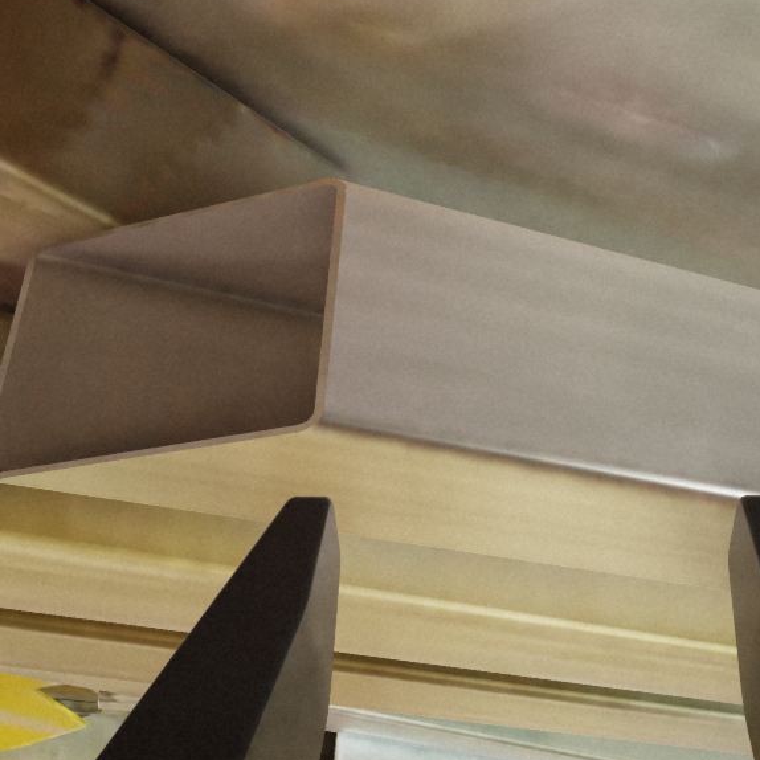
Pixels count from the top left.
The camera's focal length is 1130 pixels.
Compared with the jaws, the spot at (697, 21) is off to the right.
Centering the tool tip on the spot at (191, 336) calls for a sideways translation of 63 millimetres to the left.
For the fingertips to be even with the spot at (697, 21), the arm must advance 135 millimetres.
Looking through the camera, the spot at (191, 336) is about 216 millimetres away.
